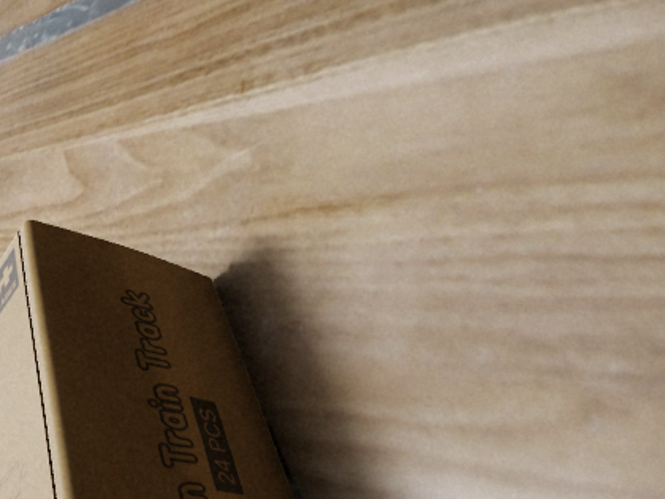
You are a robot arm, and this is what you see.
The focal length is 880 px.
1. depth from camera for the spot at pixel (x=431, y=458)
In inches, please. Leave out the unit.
8.3
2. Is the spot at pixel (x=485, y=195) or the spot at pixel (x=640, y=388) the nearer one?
spot at pixel (x=640, y=388)
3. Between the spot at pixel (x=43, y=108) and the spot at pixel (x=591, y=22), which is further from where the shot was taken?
spot at pixel (x=43, y=108)
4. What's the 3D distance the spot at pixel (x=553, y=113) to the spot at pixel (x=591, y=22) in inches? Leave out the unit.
0.9
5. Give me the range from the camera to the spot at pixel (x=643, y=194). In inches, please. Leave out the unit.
7.4
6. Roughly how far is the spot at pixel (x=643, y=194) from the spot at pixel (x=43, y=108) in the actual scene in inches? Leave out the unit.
14.4
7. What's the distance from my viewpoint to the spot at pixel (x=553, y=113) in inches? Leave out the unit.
8.3
